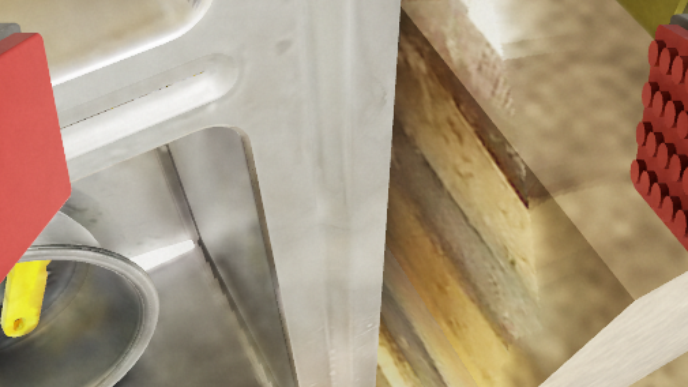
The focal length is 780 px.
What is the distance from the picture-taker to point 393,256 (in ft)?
4.363

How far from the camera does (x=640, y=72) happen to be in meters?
1.168

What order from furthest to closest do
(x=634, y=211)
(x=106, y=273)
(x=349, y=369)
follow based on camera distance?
(x=634, y=211)
(x=106, y=273)
(x=349, y=369)

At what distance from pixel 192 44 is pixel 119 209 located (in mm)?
502

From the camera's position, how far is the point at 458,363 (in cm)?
124.8

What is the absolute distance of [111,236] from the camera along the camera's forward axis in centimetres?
76.2

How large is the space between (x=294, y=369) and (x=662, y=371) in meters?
1.357

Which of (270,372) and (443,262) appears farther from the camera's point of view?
(443,262)

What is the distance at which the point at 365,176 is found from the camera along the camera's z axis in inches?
14.73

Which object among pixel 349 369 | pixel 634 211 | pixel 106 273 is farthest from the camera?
pixel 634 211

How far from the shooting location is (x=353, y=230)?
0.412 metres

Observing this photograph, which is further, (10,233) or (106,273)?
(106,273)

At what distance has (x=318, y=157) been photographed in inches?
13.97

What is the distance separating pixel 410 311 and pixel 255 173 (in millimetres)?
1098

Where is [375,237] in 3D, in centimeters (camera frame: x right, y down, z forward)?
(1.7, 2.5, 43.2)

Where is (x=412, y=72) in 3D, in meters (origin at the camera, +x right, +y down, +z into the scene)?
(0.108, -0.191, 1.241)

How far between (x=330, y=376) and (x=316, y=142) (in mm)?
308

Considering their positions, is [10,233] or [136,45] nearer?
[10,233]

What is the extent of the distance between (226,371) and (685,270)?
0.605m

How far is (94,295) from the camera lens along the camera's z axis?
29.52 inches

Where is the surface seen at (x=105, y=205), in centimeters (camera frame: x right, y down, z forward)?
(-21.9, 1.1, 72.2)

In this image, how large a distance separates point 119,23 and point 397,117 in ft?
3.394

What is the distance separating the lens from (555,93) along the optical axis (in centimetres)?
114.8
